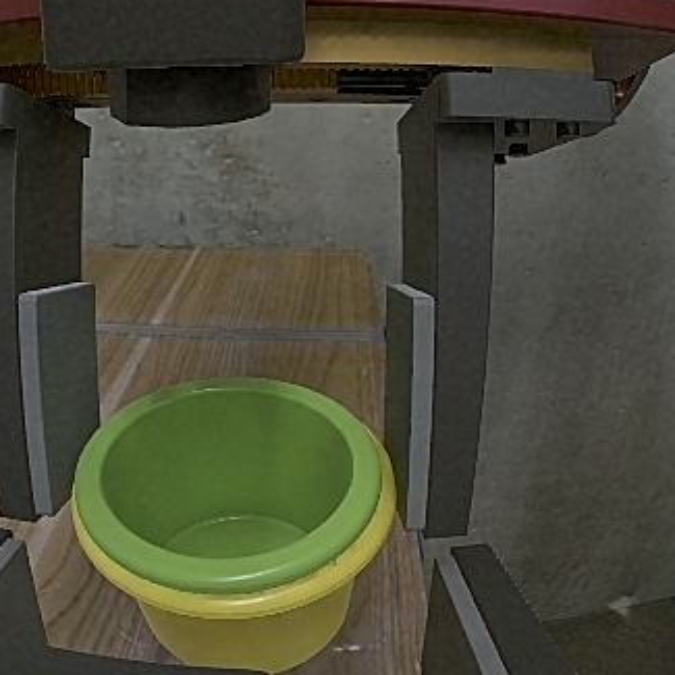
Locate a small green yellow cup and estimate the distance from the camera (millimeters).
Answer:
[144,489], 109 millimeters

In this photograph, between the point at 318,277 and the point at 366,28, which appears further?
the point at 318,277

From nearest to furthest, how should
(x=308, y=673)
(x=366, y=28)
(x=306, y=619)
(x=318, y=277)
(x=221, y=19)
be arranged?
(x=221, y=19) → (x=366, y=28) → (x=306, y=619) → (x=308, y=673) → (x=318, y=277)

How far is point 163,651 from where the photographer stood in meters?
0.26

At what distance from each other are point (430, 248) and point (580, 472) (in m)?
0.98

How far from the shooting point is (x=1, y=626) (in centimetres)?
7.6

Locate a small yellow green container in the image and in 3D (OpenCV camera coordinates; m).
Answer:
(200, 622), at (-0.020, 0.046, 0.085)

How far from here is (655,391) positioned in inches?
34.15

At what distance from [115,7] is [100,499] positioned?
0.07 metres

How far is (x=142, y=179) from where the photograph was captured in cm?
69.0

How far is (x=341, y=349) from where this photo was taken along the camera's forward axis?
1.704ft

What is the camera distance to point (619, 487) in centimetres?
96.8

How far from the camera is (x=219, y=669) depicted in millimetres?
26

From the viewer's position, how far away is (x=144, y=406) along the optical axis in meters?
0.11

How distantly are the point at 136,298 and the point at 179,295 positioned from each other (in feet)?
0.15

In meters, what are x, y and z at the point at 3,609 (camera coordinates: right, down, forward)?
(-0.051, 0.047, 0.078)

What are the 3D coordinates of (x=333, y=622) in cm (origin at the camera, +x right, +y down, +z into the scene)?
(0.0, 5.3, 10.1)

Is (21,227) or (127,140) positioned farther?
(127,140)

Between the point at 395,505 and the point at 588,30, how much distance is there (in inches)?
3.13
